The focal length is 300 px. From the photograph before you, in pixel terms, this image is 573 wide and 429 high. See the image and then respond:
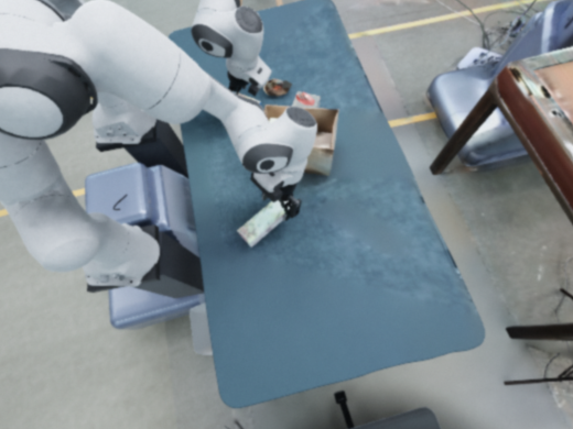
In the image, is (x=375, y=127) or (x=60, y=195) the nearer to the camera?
(x=60, y=195)

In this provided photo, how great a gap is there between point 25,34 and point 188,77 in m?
0.180

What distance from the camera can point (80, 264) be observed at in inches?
22.40

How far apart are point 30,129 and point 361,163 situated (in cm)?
85.3

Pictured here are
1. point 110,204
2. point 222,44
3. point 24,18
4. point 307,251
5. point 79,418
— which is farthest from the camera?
point 79,418

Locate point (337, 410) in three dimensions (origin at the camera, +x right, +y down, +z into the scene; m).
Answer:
(0.238, 0.908, 1.385)

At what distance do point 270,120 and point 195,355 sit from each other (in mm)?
1220

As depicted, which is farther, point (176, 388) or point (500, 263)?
point (500, 263)

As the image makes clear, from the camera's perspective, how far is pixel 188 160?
1046mm

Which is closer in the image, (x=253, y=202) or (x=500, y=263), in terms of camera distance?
(x=253, y=202)

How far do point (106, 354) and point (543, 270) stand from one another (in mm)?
2286

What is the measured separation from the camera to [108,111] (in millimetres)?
966

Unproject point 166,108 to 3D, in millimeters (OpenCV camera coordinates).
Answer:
(-175, -156, 447)

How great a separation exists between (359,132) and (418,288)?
0.541m

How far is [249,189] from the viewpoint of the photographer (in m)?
0.990

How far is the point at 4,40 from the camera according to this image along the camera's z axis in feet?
1.047

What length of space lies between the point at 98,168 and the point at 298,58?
1.501 metres

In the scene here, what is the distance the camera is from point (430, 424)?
96.7cm

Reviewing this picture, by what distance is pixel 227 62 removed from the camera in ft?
2.848

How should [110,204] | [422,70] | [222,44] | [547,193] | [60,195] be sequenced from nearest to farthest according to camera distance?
[60,195], [222,44], [110,204], [547,193], [422,70]

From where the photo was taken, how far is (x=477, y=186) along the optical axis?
1.750 m

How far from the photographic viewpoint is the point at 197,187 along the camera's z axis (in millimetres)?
1004

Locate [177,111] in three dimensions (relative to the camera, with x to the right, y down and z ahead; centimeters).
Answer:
(-16.3, -15.5, 45.9)
